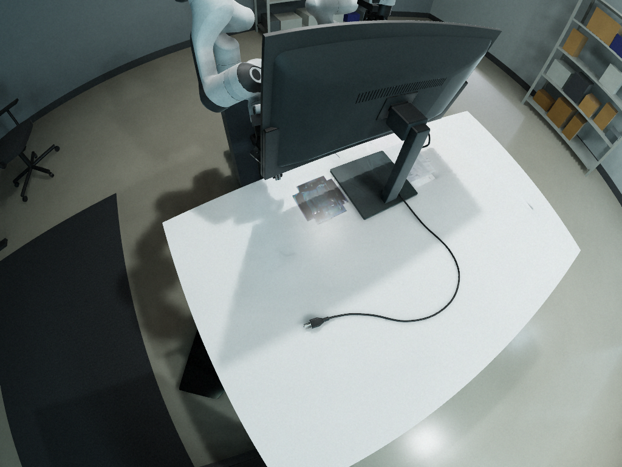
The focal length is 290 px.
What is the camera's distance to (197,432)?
1124 mm

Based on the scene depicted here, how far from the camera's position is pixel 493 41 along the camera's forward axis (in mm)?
577

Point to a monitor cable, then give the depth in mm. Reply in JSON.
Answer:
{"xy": [317, 322], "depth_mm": 700}

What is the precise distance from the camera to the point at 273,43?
363 mm

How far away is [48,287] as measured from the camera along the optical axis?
136.8 cm

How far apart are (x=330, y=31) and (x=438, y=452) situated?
178.9 cm

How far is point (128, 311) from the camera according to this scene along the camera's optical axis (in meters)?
1.376

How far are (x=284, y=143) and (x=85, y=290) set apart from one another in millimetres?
1674

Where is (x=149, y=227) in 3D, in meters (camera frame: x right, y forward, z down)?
(-1.037, 1.633, -0.041)

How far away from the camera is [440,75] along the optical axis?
23.74 inches

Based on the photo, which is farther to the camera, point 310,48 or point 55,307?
point 55,307

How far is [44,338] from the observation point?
121.0 centimetres

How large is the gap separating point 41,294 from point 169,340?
114.0cm

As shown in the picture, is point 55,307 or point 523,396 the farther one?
point 55,307

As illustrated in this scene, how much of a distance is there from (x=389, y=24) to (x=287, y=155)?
0.379 meters

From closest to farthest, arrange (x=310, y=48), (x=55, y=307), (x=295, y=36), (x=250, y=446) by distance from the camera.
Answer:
(x=295, y=36) → (x=310, y=48) → (x=250, y=446) → (x=55, y=307)

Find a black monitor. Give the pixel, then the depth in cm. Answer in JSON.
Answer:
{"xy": [354, 74], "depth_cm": 48.5}

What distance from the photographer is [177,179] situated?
180.9 cm

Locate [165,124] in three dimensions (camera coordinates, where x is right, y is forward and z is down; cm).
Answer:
(-121.8, 206.7, -90.8)
